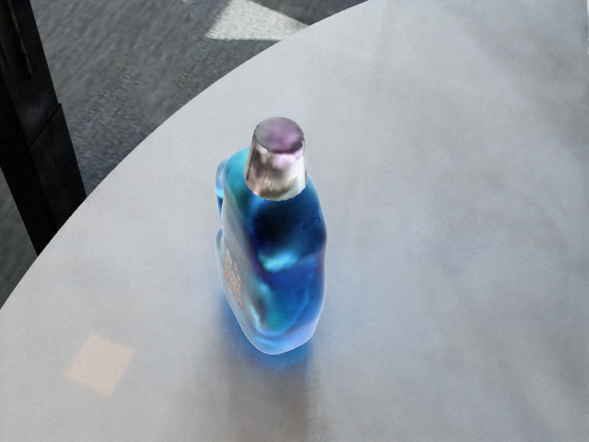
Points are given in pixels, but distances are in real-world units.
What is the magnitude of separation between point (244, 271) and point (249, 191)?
40 mm

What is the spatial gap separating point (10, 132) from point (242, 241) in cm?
54.8

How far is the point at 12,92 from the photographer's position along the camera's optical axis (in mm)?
674

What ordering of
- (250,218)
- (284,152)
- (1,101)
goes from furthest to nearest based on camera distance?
1. (1,101)
2. (250,218)
3. (284,152)

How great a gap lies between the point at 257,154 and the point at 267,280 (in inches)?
2.12

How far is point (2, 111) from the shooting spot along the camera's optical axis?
0.694m

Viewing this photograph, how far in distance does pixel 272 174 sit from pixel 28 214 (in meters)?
0.686

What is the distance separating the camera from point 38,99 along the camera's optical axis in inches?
28.59

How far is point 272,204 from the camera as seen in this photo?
24.5cm

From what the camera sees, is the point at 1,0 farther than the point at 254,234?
Yes

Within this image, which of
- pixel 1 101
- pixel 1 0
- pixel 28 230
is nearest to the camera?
pixel 1 0

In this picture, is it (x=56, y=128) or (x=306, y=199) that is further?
(x=56, y=128)

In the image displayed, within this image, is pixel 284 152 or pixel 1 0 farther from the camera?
pixel 1 0

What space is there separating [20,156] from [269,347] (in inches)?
21.53

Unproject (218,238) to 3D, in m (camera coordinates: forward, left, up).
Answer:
(0.311, 0.035, -0.008)

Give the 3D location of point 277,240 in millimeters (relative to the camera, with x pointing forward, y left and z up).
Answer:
(248, 6, -7)

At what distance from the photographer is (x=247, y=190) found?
0.248m

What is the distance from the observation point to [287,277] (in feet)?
0.852

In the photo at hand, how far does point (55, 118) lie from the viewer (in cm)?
77.0

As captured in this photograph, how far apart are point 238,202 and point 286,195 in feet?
0.066

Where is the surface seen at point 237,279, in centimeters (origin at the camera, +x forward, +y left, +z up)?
(28.4, 2.4, -2.5)

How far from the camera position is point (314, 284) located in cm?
27.1

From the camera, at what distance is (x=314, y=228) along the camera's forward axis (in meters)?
0.252
